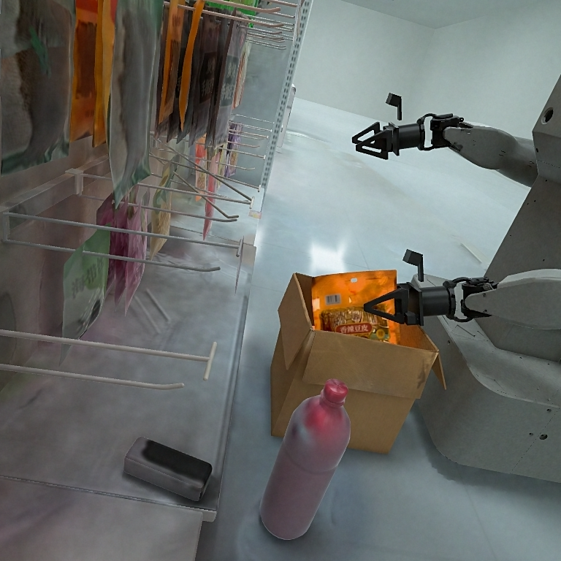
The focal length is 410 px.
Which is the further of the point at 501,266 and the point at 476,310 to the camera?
the point at 501,266

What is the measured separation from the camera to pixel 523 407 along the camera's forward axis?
75.1cm

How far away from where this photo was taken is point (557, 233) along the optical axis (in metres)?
0.79

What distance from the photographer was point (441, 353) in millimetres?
904

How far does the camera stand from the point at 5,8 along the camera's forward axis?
315 mm

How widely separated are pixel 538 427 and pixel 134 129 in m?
0.85

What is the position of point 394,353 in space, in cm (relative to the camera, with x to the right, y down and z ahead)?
(20.3, 13.0, 73.3)

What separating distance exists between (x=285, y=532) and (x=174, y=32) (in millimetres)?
832

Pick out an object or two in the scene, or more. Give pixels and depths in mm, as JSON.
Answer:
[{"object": "orange packet", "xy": [186, 88], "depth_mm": 688}, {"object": "black grey block", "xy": [146, 461], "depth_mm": 527}, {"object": "red capped bottle", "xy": [291, 518], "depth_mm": 618}]

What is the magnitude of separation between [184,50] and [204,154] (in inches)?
17.88

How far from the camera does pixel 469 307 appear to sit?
76.1 cm

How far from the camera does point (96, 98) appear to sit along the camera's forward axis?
528 mm

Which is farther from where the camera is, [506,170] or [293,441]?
[506,170]

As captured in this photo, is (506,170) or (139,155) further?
(506,170)

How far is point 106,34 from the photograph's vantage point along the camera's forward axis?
0.50m

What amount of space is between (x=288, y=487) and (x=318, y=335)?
239 mm

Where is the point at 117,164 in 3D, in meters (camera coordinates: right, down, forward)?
(-0.148, -0.106, 0.374)

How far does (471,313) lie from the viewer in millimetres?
774
